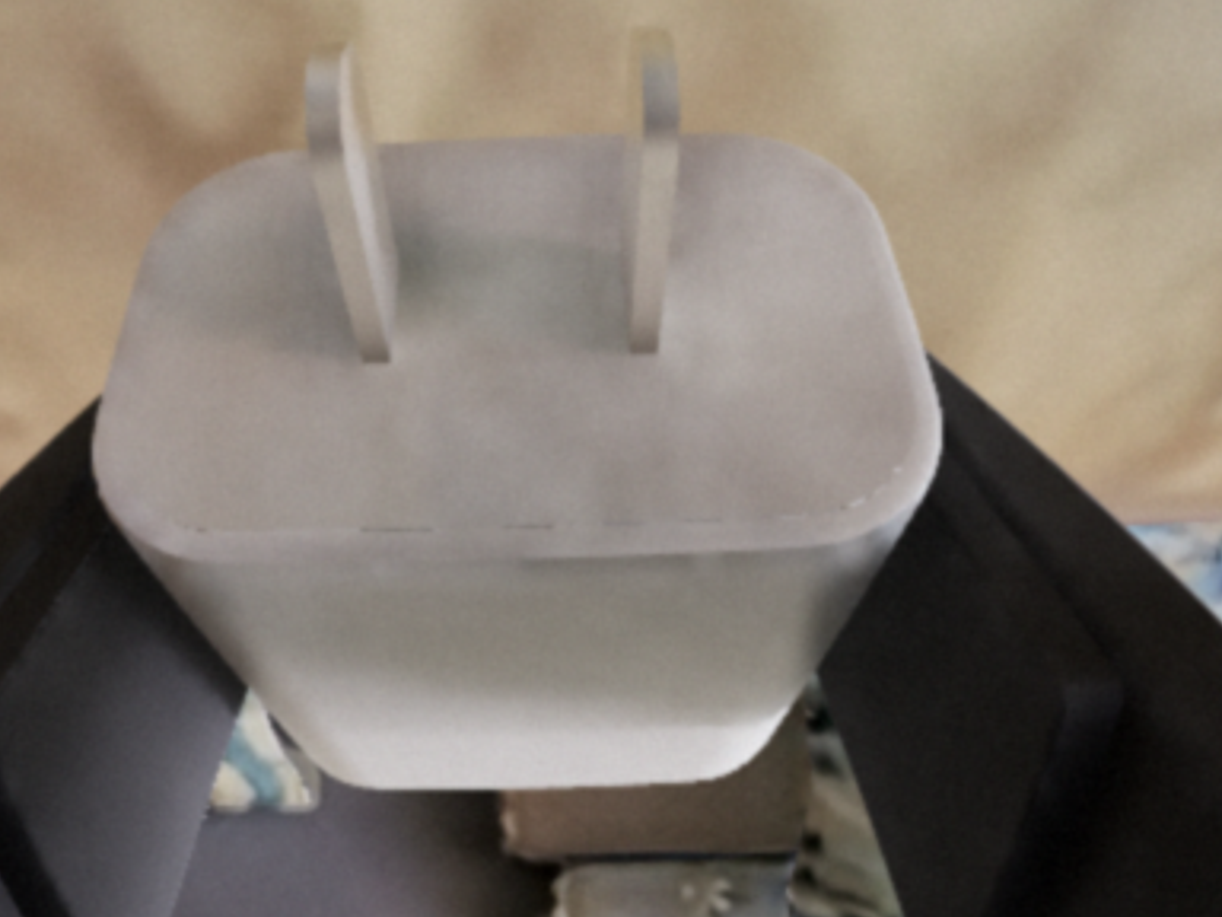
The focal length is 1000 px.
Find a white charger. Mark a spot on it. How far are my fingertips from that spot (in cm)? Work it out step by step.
Where the fingertips would meet: pixel (524, 481), depth ≈ 7.5 cm
White charger: pixel (418, 431), depth ≈ 4.5 cm
Forward = object depth - fingertip depth = 4.5 - 7.5 = -3.0 cm
Right of the fingertips ≈ -0.5 cm
Down from the fingertips ≈ -0.4 cm
Total distance = √(forward² + right² + down²) = √((-3.0)² + (-0.5)² + (-0.4)²) = 3.1 cm
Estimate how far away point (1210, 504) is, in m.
0.313
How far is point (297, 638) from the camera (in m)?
0.049
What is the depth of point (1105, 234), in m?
0.203
